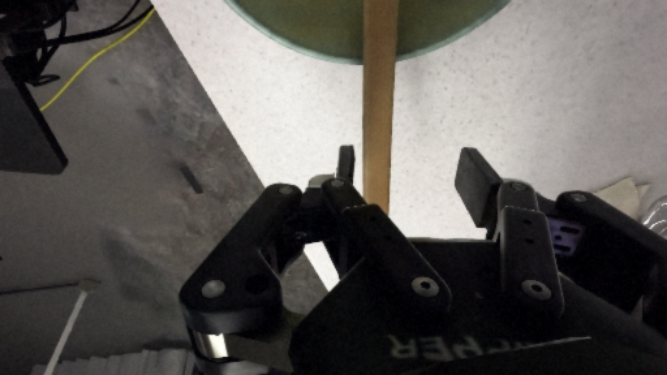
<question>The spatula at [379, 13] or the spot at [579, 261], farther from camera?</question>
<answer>Farther: the spatula at [379, 13]</answer>
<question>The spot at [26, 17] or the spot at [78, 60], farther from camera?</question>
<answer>Farther: the spot at [78, 60]</answer>
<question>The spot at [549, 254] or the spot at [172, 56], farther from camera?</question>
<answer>Farther: the spot at [172, 56]</answer>
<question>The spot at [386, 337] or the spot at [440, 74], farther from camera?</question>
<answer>Farther: the spot at [440, 74]</answer>
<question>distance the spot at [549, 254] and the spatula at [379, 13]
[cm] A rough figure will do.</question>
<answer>The distance is about 13 centimetres.</answer>
